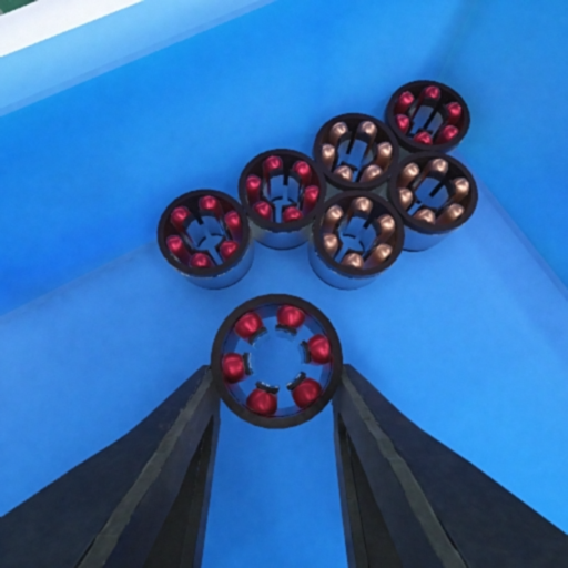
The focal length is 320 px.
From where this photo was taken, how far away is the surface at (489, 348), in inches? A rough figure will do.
Its depth is about 5 in.
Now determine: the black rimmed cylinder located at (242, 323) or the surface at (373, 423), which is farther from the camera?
It's the black rimmed cylinder located at (242, 323).
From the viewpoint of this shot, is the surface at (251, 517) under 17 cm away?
Yes.
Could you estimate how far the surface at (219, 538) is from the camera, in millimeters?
Around 119 mm.
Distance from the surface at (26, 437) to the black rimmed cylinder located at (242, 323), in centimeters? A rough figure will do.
They're about 11 cm apart.
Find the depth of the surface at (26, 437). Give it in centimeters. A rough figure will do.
Looks like 13 cm.
